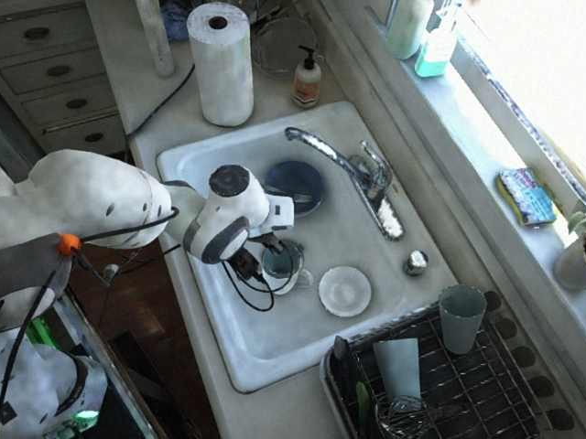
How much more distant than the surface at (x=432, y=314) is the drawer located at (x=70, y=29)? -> Roughly 54cm.
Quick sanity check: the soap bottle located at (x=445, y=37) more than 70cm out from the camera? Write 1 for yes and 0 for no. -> 1
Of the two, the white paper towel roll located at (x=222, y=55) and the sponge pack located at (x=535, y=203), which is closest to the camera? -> Closer: the sponge pack
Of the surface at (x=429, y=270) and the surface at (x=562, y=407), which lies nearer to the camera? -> The surface at (x=562, y=407), it seems.
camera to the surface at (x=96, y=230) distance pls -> 52cm from the camera.
